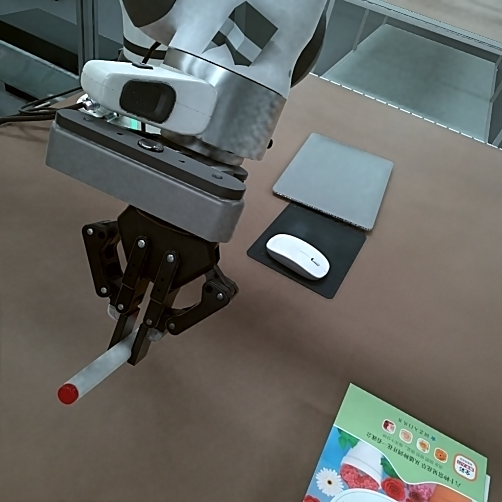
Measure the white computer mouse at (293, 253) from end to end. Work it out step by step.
Physical size ≈ 11.2 cm
Opposite edges: (270, 239), (326, 273)
Apparent size = √((326 - 270)² + (273 - 239)²) = 66 px
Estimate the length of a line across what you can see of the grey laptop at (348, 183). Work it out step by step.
Physical size ≈ 21.0 cm
Opposite edges: (291, 161), (382, 197)
Apparent size = √((382 - 291)² + (197 - 161)²) = 98 px
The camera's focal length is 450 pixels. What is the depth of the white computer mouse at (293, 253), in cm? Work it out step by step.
Depth = focal length × physical size / apparent size = 450 × 11.2 / 66 = 76.4 cm
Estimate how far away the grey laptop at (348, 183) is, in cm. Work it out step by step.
Depth = focal length × physical size / apparent size = 450 × 21.0 / 98 = 96.4 cm
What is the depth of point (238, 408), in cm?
55.9
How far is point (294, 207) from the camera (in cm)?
88.7
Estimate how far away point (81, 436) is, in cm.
49.6
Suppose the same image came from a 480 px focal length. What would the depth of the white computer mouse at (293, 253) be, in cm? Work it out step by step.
Depth = focal length × physical size / apparent size = 480 × 11.2 / 66 = 81.5 cm
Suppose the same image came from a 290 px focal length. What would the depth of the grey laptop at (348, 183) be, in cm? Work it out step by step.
Depth = focal length × physical size / apparent size = 290 × 21.0 / 98 = 62.1 cm
